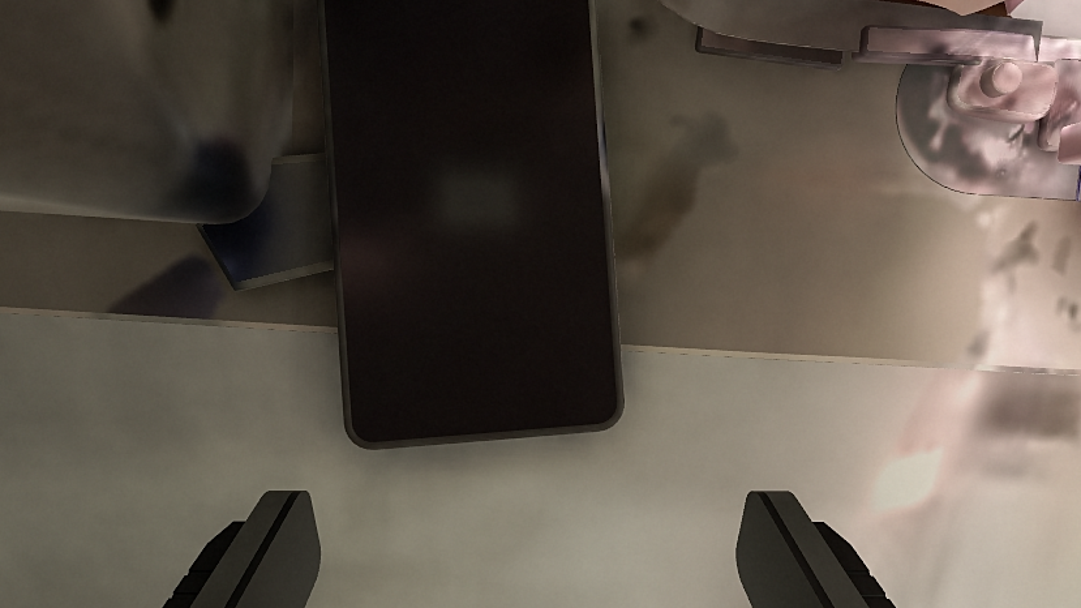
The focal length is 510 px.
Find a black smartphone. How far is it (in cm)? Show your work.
Position in the image: (515, 72)
Edges: (328, 185), (608, 167)
Size in the image = √((608 - 328)² + (185 - 167)²) = 281 px
Physical size ≈ 7.5 cm
Depth = focal length · physical size / size in the image = 510 · 7.5 / 281 = 13.6 cm
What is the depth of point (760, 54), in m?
0.151
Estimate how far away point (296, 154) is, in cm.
15.5
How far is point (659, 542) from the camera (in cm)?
16.4
